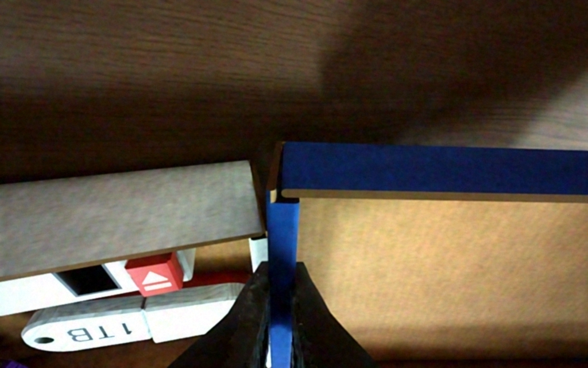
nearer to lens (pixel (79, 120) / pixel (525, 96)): Pixel (79, 120)
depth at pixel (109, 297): 15 cm
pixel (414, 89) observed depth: 13 cm
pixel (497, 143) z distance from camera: 18 cm
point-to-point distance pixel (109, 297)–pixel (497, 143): 32 cm
